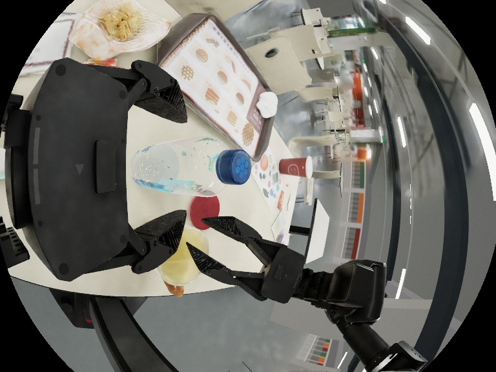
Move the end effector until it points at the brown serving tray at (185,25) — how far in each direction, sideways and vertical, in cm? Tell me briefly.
7.9cm to the left and 31.9cm up.
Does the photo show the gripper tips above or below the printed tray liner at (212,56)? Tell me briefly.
In the photo, the gripper tips are below the printed tray liner at (212,56).
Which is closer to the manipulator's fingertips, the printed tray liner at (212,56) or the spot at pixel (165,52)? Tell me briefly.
It would be the spot at pixel (165,52).
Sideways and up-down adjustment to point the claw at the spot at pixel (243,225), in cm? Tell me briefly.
5.2cm to the right and 8.9cm down.
